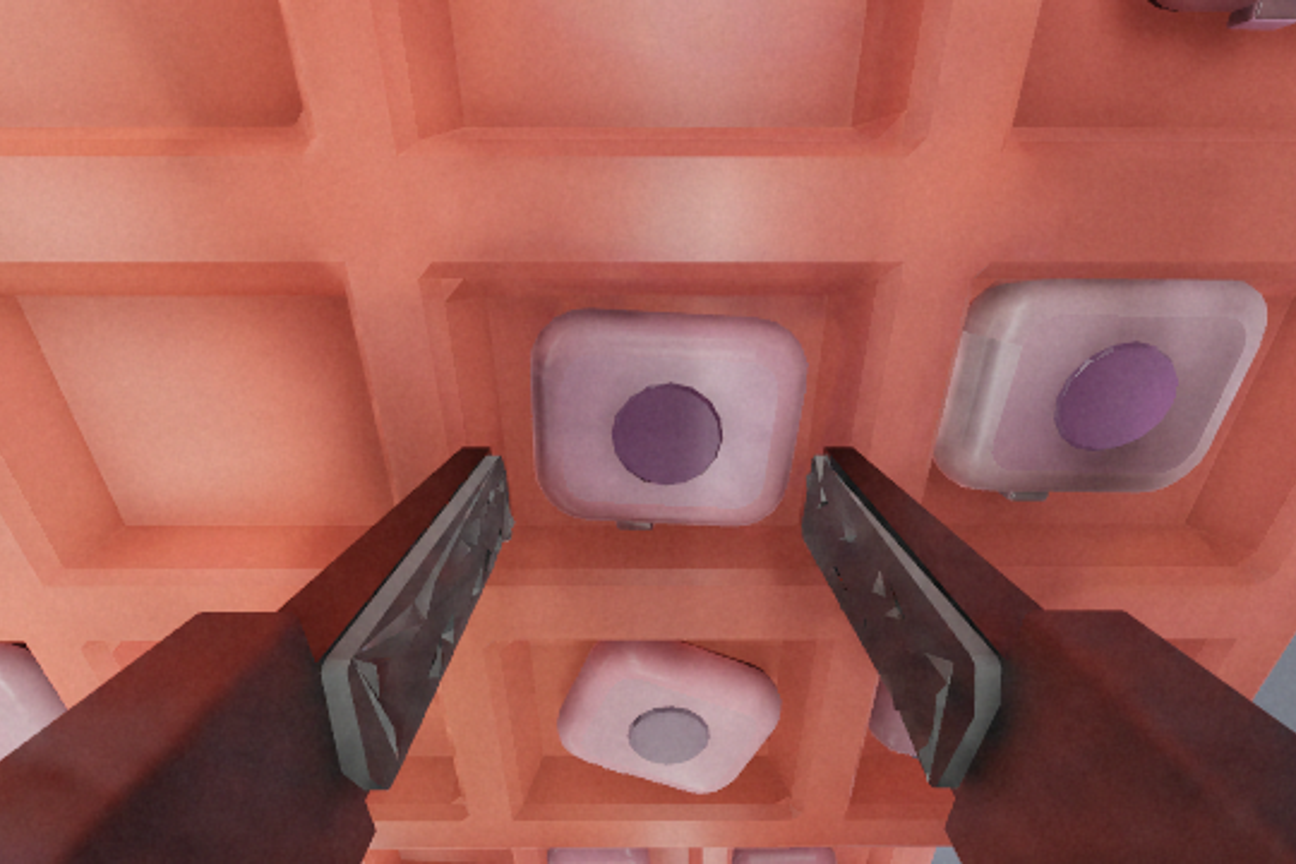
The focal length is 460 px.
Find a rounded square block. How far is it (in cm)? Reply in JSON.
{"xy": [606, 452], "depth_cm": 7.8}
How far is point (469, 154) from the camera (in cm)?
6.2
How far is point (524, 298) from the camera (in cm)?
7.9
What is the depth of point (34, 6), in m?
0.065
